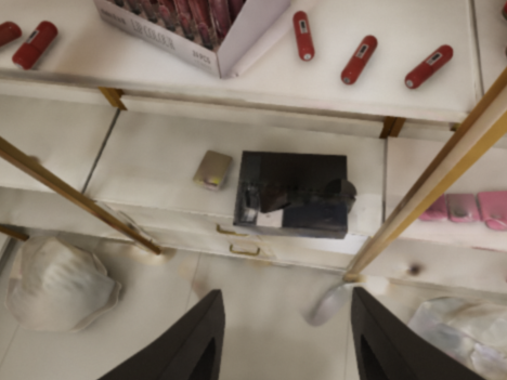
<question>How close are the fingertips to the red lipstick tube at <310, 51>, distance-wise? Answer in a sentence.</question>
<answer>The red lipstick tube at <310, 51> sits 37.9 cm from the gripper's fingertips.</answer>
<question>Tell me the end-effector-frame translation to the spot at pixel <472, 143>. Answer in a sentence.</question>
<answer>Using the gripper's own axes, the move from the fingertips to the spot at pixel <472, 143> is 23.2 cm right, 3.1 cm down and 30.7 cm forward.</answer>
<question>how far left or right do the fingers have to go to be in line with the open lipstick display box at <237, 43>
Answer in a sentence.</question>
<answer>Taken left-right from the claw, the open lipstick display box at <237, 43> is located 6.2 cm left.</answer>
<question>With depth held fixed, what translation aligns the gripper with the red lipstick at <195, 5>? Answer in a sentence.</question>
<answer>Aiming the tool tip at the red lipstick at <195, 5> without moving forward requires 11.1 cm left and 12.0 cm up.</answer>
